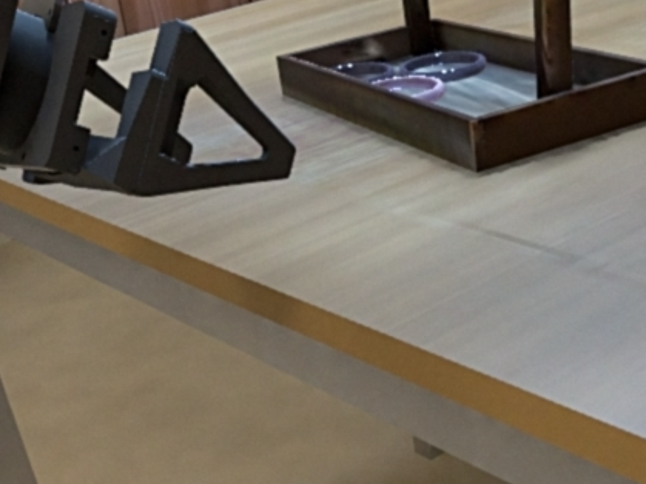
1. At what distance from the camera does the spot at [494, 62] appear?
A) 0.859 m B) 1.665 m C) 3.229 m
A
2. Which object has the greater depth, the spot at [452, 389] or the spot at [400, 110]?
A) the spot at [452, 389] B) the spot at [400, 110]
B
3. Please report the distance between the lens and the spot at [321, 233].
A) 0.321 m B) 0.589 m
B
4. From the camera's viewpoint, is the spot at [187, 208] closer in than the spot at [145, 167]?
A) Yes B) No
B
